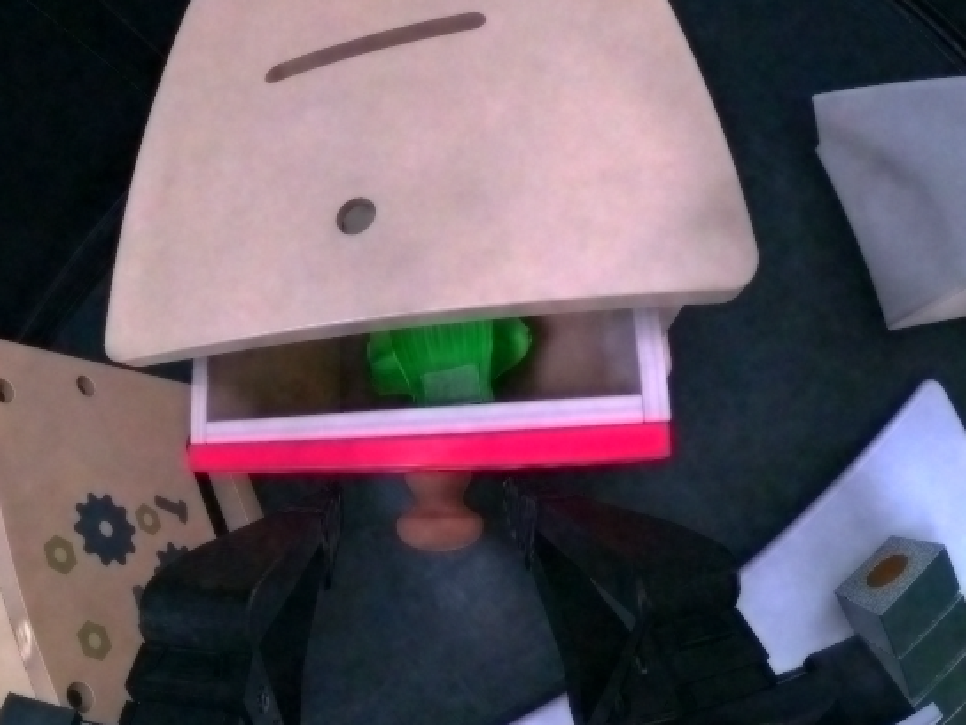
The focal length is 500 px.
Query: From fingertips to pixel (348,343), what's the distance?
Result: The gap is 8 cm.
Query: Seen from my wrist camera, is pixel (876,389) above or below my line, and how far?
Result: It's 3 cm up.
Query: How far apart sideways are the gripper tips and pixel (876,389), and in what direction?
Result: Estimate: 19 cm right.
